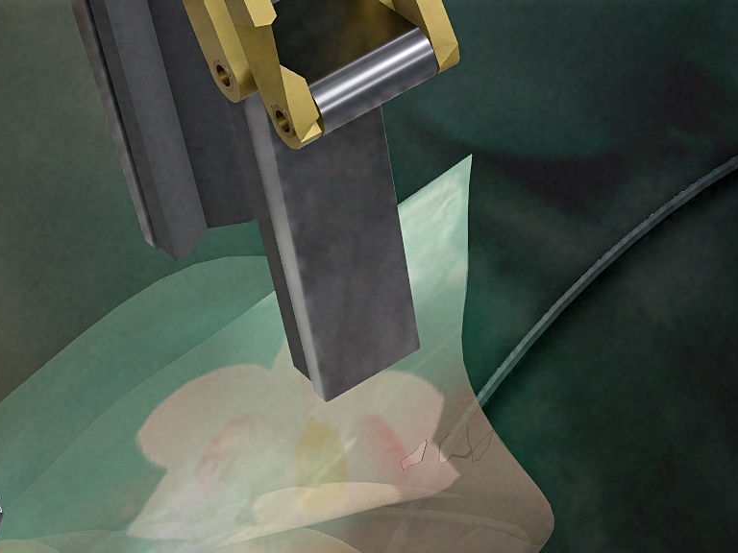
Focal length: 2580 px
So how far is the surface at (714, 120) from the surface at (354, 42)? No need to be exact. 1.1 m
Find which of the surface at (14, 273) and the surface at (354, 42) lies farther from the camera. the surface at (14, 273)
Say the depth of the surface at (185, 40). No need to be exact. 0.5 m
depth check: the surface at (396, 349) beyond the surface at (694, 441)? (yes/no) no
